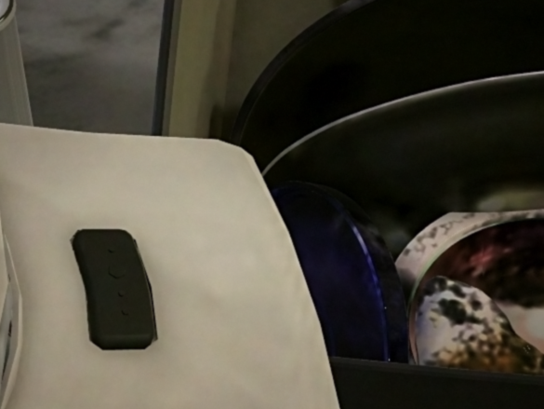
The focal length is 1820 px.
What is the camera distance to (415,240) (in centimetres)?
45.4

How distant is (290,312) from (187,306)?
1.6cm

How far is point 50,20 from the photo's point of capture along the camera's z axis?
60.3 cm

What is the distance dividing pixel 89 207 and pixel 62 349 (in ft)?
0.089

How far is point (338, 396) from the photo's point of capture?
1.244 feet

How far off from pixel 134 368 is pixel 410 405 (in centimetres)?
13.7

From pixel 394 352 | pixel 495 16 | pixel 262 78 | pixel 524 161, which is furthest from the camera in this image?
pixel 495 16

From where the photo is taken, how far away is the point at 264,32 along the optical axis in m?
0.590

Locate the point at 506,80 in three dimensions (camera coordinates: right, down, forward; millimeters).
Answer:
(59, -31, 462)

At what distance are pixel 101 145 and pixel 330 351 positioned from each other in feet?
0.593

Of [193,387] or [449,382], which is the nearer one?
[193,387]

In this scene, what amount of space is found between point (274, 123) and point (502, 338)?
0.130 meters

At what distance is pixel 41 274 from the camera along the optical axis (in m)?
0.259

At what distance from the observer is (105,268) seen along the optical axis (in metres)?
0.261

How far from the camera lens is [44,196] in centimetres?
26.9

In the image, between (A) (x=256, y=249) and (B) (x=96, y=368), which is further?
(A) (x=256, y=249)

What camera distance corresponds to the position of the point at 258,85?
51.5 cm

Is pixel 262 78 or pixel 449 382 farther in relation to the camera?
pixel 262 78

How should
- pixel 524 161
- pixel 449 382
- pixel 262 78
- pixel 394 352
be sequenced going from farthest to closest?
pixel 262 78, pixel 524 161, pixel 394 352, pixel 449 382

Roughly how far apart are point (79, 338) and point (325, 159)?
219mm

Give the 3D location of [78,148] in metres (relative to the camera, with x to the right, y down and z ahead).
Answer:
(-0.029, -0.009, 0.278)

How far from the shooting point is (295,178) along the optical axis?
1.547 feet

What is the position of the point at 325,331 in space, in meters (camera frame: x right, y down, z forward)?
(0.013, 0.031, 0.452)
